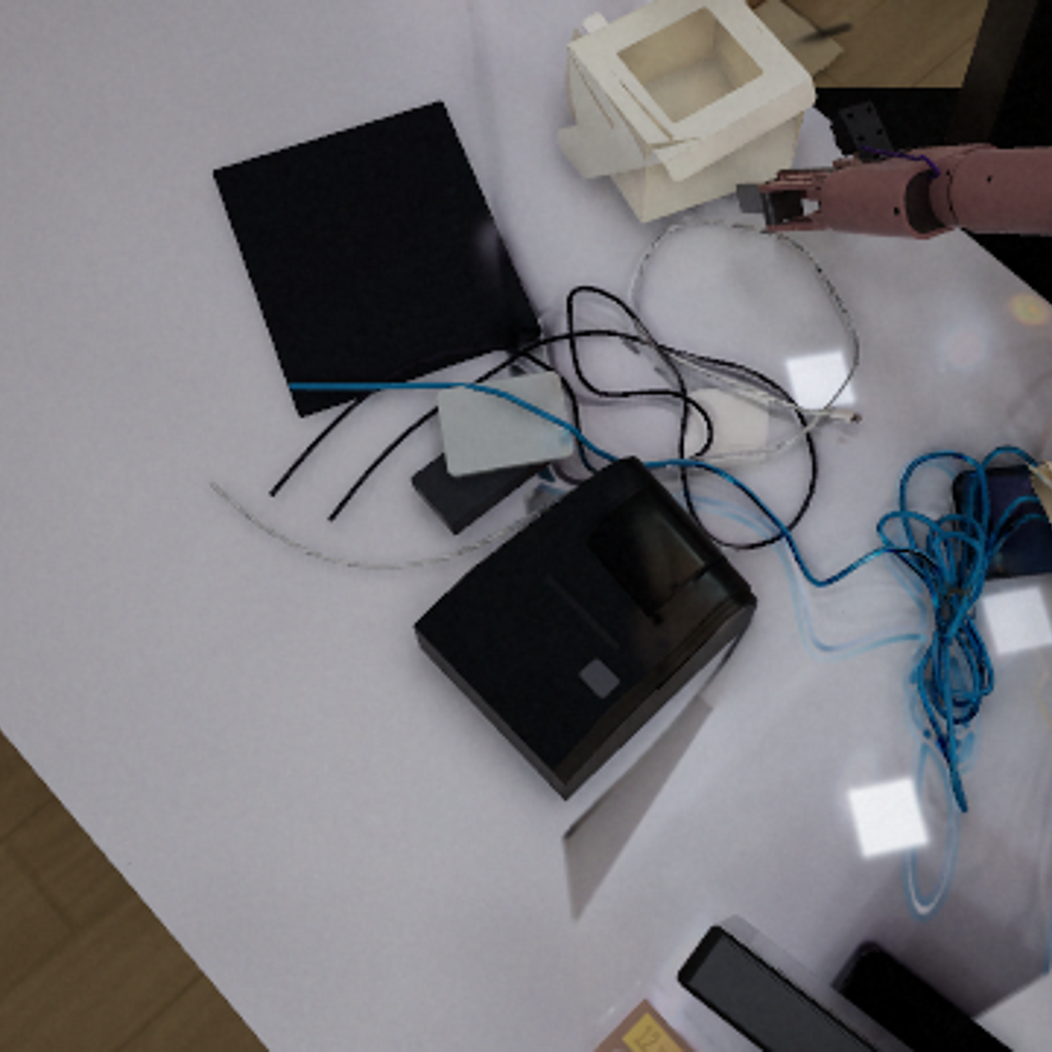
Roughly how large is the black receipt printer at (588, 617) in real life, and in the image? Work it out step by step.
True size ≈ 17.7 cm
Opposite edges: (485, 716), (692, 520)
Apparent size = √((692 - 485)² + (716 - 520)²) = 285 px
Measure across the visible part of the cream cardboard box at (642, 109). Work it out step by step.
True size ≈ 18.5 cm
Opposite edges: (558, 139), (794, 58)
Apparent size = √((794 - 558)² + (139 - 58)²) = 250 px
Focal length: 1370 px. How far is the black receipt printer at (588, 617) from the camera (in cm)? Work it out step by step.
Depth = focal length · true size / apparent size = 1370 · 17.7 / 285 = 85.1 cm
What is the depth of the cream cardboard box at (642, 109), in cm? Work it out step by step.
Depth = focal length · true size / apparent size = 1370 · 18.5 / 250 = 101.4 cm
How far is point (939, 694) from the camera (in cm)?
88.9
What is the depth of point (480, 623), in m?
0.844
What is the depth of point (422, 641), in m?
0.869
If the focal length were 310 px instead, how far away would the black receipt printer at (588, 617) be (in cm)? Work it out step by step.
Depth = focal length · true size / apparent size = 310 · 17.7 / 285 = 19.3 cm
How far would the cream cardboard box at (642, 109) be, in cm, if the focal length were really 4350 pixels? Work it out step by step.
Depth = focal length · true size / apparent size = 4350 · 18.5 / 250 = 321.9 cm
